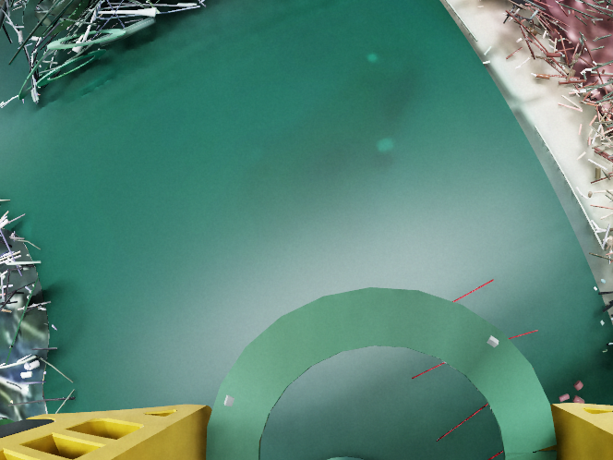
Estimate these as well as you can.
Estimate depth: the spot at [335, 137]. Give it in cm.

roughly 28 cm

distance from camera to the spot at [1, 126] in cm?

roughly 35 cm

Along the viewing direction, how far away is the spot at [324, 117] in cm?

roughly 28 cm

Could you estimate how far the spot at [166, 394] is from the camera in cm?

roughly 25 cm

Does the camera see the spot at [414, 284] from a shorter distance than the spot at [586, 415]?

no

